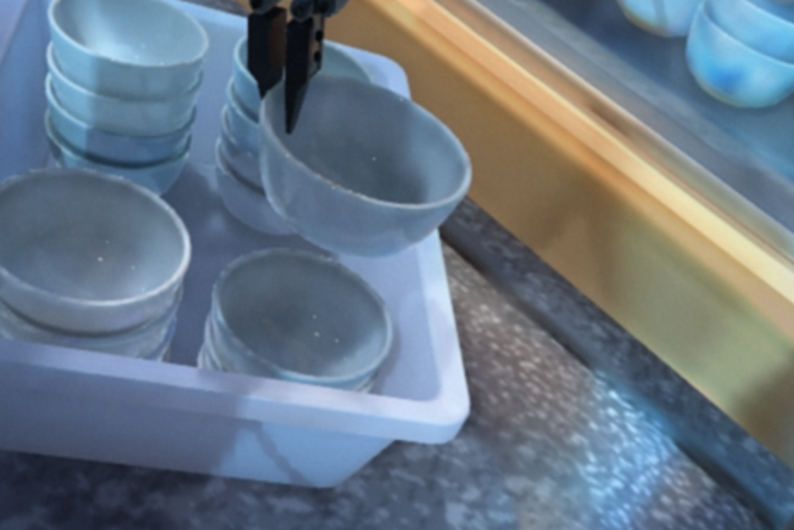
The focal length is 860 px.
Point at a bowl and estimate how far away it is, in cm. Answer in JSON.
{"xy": [409, 167], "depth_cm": 48.5}
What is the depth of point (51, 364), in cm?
42.2
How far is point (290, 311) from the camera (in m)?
0.575
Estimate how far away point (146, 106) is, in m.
0.612
